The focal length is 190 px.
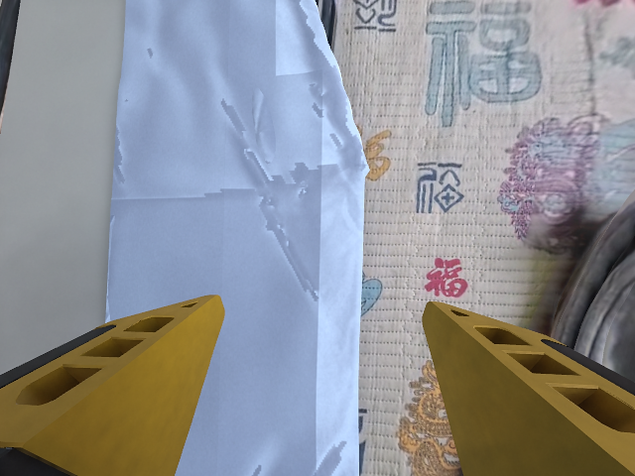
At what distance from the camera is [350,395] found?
179 mm

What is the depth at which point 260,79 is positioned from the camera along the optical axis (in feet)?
0.660

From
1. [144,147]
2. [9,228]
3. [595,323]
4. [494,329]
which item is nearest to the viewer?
[494,329]

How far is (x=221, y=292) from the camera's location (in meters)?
0.197

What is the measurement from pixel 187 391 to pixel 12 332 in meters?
0.370

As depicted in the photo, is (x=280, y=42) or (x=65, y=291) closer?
(x=280, y=42)

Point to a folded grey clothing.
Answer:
(572, 310)

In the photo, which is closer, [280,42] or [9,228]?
[280,42]

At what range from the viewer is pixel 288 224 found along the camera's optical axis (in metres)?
0.194

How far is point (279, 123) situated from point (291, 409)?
0.921 ft

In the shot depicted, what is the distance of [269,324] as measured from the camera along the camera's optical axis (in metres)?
0.193

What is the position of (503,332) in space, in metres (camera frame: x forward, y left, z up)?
(0.066, -0.063, -0.032)

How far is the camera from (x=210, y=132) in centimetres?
20.3

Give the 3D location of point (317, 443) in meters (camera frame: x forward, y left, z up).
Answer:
(0.184, 0.000, -0.194)

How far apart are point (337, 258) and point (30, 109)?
43.4 cm

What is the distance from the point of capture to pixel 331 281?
0.600 feet

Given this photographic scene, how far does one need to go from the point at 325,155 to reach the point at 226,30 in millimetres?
173

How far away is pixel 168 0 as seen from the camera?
0.224m
